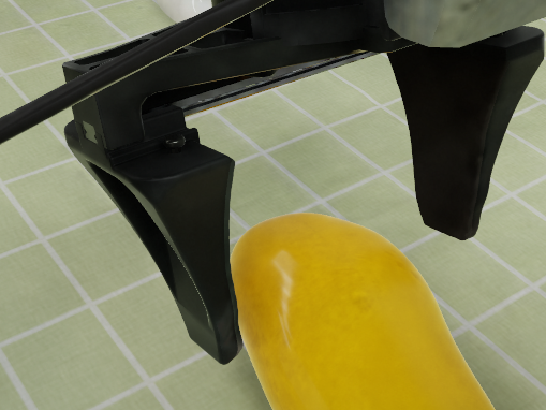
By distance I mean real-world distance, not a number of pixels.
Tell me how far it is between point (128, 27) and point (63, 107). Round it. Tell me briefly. Approximately 39 cm.
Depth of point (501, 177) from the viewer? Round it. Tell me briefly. Estimated at 40 cm.
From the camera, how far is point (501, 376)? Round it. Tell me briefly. Point (501, 376) sits about 31 cm away.
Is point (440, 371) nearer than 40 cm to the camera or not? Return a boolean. True
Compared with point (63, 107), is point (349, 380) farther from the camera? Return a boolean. True
